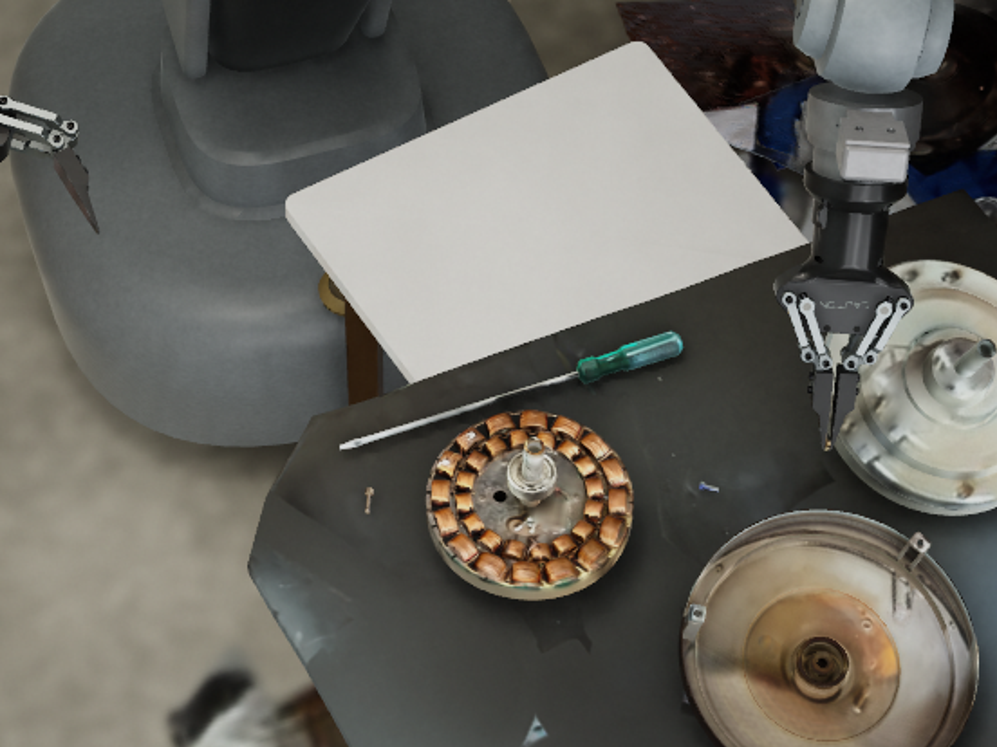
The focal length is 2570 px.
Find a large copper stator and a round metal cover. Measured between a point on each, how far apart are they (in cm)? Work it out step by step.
Large copper stator: at (540, 534), depth ≈ 179.3 cm
Round metal cover: at (833, 612), depth ≈ 179.9 cm
Difference across the image ≈ 21.1 cm
Depth difference = 179.9 − 179.3 = 0.6 cm
Distance = √(difference across the image² + depth difference²) = √(21.1² + 0.6²) = 21.1 cm
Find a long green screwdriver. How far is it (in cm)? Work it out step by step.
Position in the image: (674, 345)
Opposite edges: (339, 446), (681, 341)
Apparent size = √((681 − 339)² + (446 − 341)²) = 358 px
Actual size ≈ 26.6 cm
Depth = focal length × actual size ÷ apparent size = 2570 × 26.6 ÷ 358 = 191.0 cm
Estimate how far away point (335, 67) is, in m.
2.556
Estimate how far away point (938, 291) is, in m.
1.862
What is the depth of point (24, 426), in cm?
272.4
